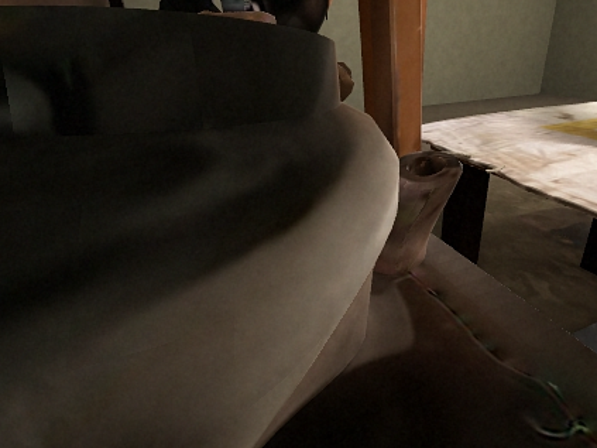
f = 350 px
point column 148, row 143 distance from point column 72, row 163 (millimetres): 16
point column 188, row 327 distance from point column 474, row 130 (millimetres): 427
point column 240, row 378 distance from point column 82, row 362 (millimetres): 31
